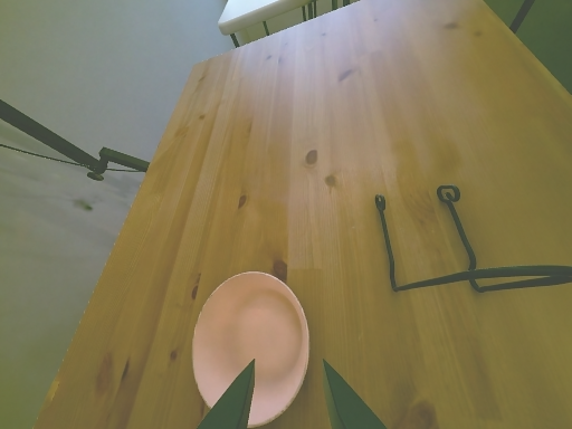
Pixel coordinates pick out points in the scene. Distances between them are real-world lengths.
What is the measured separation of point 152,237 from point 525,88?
2.083ft

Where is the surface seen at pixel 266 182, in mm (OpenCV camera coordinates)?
(-34, -56, 331)

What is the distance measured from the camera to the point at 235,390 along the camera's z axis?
85 millimetres

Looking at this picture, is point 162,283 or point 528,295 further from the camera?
point 162,283

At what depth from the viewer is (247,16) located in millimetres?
655

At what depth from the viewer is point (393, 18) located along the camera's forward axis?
0.422 metres

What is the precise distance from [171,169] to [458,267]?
1.738 feet

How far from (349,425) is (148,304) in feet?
1.111

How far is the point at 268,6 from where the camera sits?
0.628m

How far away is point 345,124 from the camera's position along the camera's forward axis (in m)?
0.333

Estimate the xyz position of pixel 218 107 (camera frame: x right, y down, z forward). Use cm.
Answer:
(-17.4, -27.5, 48.5)

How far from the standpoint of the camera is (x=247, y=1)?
27.67 inches

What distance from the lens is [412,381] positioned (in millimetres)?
176

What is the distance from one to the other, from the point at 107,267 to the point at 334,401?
0.458 metres

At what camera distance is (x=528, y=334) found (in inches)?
6.57

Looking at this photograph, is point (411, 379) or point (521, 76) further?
point (521, 76)

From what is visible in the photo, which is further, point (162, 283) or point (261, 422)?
point (162, 283)
